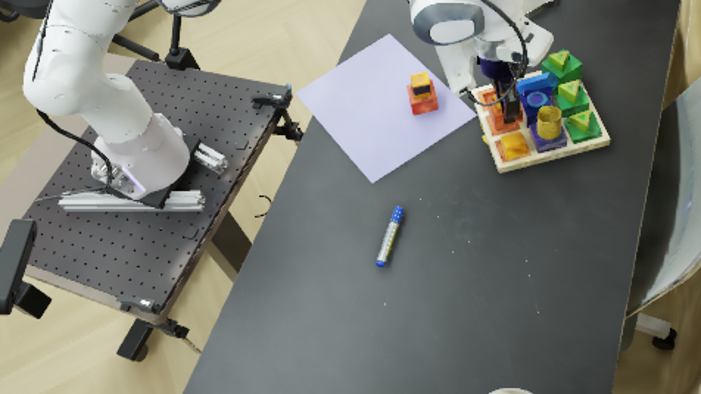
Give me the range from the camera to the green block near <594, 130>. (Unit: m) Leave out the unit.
1.27
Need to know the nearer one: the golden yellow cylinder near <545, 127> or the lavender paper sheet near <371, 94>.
golden yellow cylinder
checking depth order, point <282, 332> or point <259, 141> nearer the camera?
point <282, 332>
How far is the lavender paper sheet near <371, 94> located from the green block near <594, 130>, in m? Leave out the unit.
0.47
